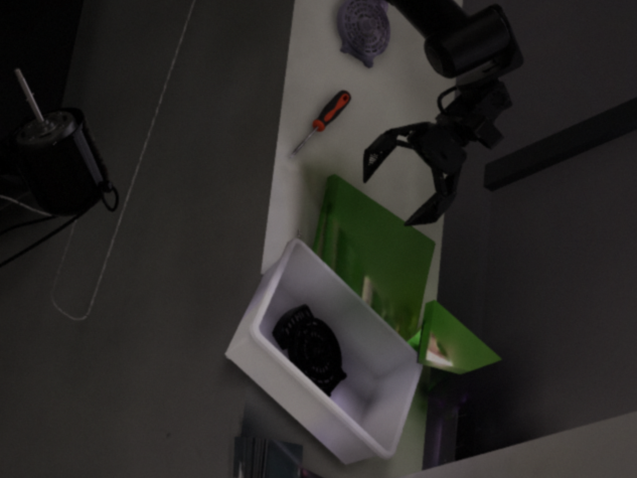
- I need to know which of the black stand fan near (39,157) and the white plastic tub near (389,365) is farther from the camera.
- the white plastic tub
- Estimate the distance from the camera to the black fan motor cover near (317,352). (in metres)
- about 2.56 meters
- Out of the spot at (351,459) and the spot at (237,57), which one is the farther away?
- the spot at (237,57)
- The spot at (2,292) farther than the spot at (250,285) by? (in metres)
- about 0.66 meters
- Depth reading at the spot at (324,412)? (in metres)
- about 2.47 meters
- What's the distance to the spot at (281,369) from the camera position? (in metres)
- about 2.43 meters
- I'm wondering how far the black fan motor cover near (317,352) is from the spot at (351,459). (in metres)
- about 0.17 meters
